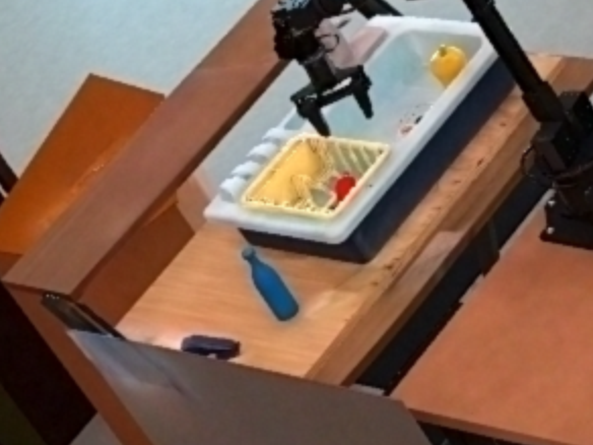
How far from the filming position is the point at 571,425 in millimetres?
3456

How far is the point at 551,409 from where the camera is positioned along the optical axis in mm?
3495

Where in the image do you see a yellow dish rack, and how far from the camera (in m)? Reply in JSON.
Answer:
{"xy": [297, 179], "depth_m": 3.926}

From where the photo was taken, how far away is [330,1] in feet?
12.192

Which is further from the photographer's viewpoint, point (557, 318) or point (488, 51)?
point (488, 51)

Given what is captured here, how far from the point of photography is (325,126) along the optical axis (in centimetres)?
385.7

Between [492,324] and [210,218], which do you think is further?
[210,218]

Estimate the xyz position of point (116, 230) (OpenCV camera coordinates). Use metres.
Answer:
(-0.234, 0.011, 4.047)

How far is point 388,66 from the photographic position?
405.8 cm

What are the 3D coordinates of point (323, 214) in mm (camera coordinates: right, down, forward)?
(34, -10, 3809)

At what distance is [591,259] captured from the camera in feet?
12.037

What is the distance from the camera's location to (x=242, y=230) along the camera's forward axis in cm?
398.2

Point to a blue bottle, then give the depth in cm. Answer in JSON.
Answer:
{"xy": [277, 295], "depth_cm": 382.0}

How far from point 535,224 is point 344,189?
257 mm

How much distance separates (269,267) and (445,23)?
17.26 inches

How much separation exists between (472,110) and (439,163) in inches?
3.30

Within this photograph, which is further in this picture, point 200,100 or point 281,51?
point 200,100

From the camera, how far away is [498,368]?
3599 millimetres

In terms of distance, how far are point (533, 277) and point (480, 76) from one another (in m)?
0.327
